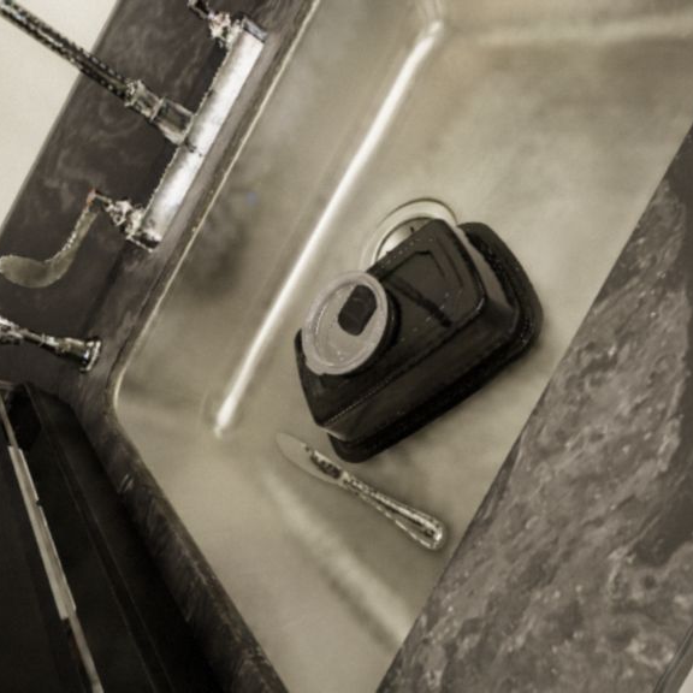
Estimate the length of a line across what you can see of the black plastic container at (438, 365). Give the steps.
True size ≈ 21.2 cm
Edge pixels: (310, 412), (516, 258)
Apparent size = √((516 - 310)² + (412 - 258)²) = 257 px
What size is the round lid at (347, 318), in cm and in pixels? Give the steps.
True size ≈ 8.8 cm
Edge pixels: (347, 271), (347, 374)
Apparent size = 374 - 271 = 103 px
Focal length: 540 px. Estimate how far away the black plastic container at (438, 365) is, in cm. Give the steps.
Depth = focal length · true size / apparent size = 540 · 21.2 / 257 = 44.5 cm
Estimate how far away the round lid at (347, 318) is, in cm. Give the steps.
Depth = focal length · true size / apparent size = 540 · 8.8 / 103 = 46.1 cm
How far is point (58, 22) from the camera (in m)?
0.50
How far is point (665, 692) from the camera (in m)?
0.18
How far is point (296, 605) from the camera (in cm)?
37.4
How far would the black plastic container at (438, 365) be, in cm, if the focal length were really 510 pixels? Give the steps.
Depth = focal length · true size / apparent size = 510 · 21.2 / 257 = 42.1 cm
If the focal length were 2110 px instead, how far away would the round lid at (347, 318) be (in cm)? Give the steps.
Depth = focal length · true size / apparent size = 2110 · 8.8 / 103 = 180.3 cm
